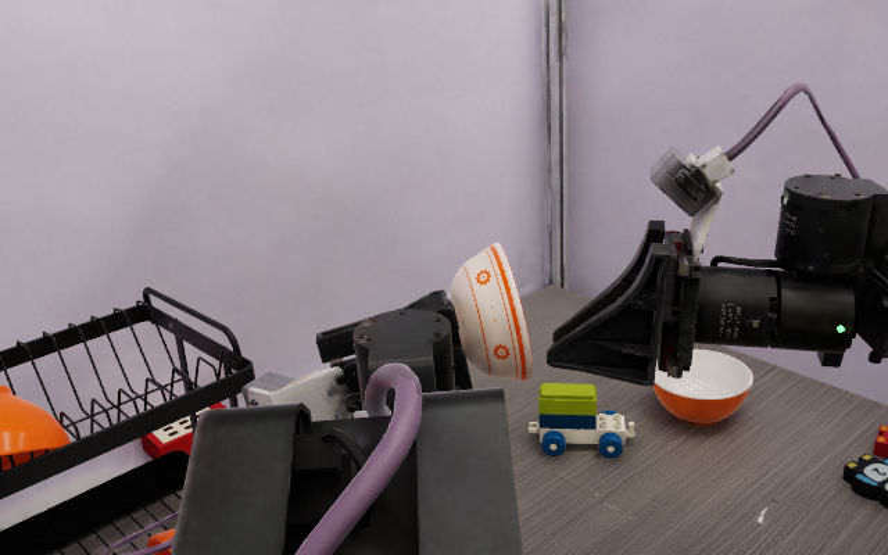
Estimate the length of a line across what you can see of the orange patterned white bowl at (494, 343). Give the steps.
True size ~ 10.0 cm
Edge pixels: (472, 258), (507, 378)
Apparent size = sqrt((507 - 472)**2 + (378 - 258)**2) = 125 px
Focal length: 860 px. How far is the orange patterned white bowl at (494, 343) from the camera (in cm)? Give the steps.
Distance from the camera = focal length * true size / apparent size = 860 * 10.0 / 125 = 68.8 cm
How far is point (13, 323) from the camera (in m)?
0.90
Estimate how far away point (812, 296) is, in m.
0.58
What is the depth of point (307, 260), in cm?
112.9
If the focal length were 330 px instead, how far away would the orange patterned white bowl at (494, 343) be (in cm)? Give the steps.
Distance from the camera = focal length * true size / apparent size = 330 * 10.0 / 125 = 26.4 cm
